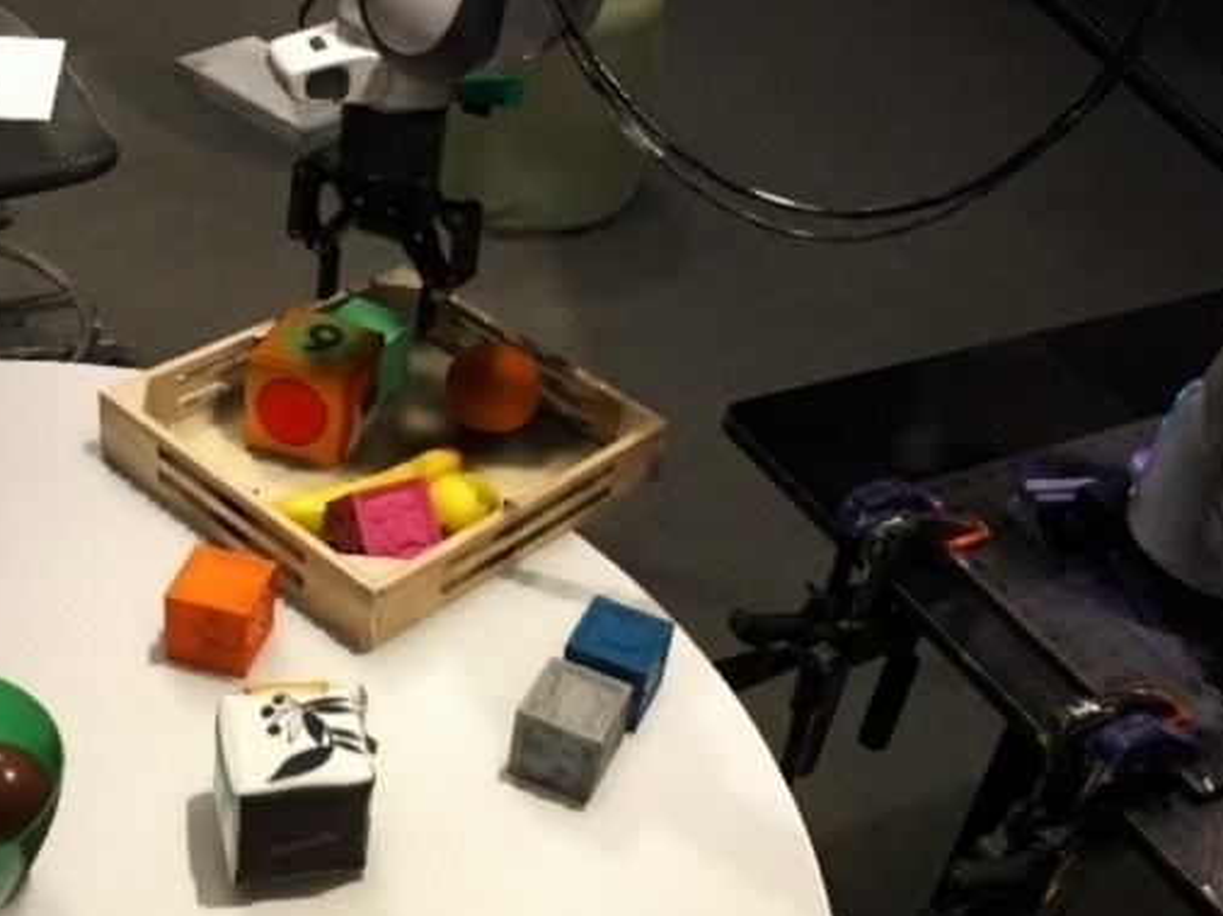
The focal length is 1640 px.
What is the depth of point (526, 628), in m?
1.09
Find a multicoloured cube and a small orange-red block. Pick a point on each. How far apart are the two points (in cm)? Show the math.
Multicoloured cube: at (320, 405), depth ~ 116.5 cm
Small orange-red block: at (219, 582), depth ~ 101.3 cm
Gap across the image ~ 12.8 cm
Depth gap = 116.5 - 101.3 = 15.2 cm
Total distance = sqrt(gap across the image**2 + depth gap**2) = sqrt(12.8**2 + 15.2**2) = 19.9 cm
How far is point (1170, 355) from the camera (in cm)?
138.0
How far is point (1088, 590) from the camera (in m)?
1.10
